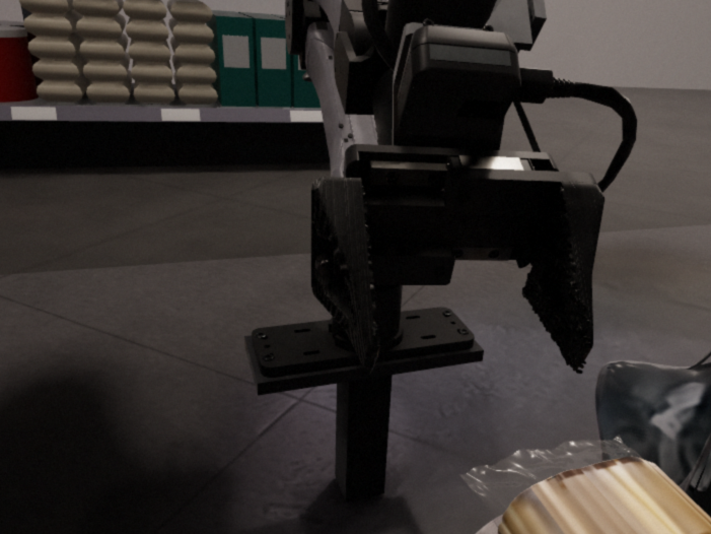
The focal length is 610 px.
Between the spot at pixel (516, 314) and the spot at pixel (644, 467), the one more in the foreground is the spot at pixel (644, 467).
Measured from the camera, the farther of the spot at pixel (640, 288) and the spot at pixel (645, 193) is the spot at pixel (645, 193).
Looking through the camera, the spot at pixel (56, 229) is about 130.4 cm away.
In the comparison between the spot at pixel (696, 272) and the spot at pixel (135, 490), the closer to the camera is the spot at pixel (135, 490).
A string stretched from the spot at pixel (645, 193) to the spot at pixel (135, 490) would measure 164.1 cm.
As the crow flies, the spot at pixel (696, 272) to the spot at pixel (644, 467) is 115.5 cm.
